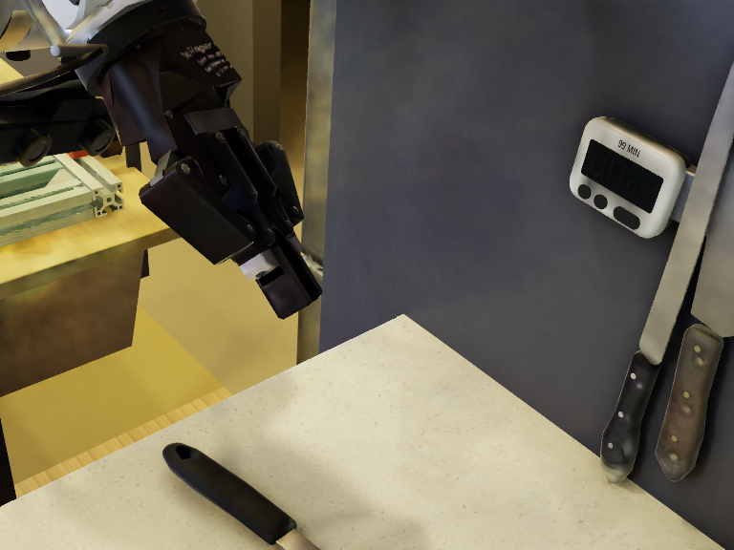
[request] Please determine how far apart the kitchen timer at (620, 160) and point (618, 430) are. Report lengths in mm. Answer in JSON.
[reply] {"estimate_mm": 222}
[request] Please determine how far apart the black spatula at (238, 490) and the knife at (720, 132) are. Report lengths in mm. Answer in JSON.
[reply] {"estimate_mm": 418}
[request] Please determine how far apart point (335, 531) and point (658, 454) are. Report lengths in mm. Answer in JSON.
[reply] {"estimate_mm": 251}
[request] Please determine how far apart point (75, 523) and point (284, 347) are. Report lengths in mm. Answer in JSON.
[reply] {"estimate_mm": 1610}
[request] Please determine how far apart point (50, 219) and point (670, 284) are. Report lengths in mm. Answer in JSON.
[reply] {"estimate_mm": 694}
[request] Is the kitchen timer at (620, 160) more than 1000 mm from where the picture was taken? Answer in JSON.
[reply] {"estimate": false}
